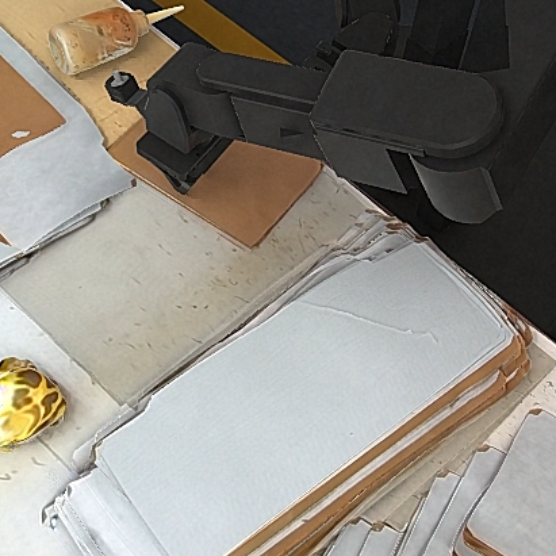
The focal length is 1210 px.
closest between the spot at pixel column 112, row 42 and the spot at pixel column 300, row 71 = spot at pixel column 300, row 71
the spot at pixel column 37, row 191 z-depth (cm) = 134
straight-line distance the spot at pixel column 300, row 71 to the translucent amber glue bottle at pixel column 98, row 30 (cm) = 39
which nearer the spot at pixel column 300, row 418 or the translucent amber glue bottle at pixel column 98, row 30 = spot at pixel column 300, row 418
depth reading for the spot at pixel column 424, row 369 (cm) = 124
